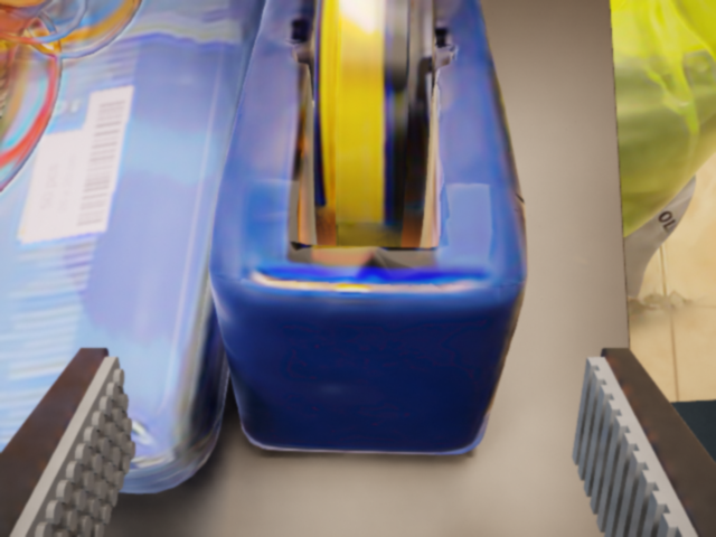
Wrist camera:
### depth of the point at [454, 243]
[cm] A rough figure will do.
Somewhere near 16 cm.

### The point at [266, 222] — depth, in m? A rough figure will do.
About 0.16 m from the camera.

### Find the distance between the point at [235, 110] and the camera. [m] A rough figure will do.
Roughly 0.21 m.

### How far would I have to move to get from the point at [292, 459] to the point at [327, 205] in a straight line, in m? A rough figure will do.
I'd say 0.09 m.

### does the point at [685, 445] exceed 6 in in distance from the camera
No

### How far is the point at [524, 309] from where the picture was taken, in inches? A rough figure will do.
Close to 10 in.

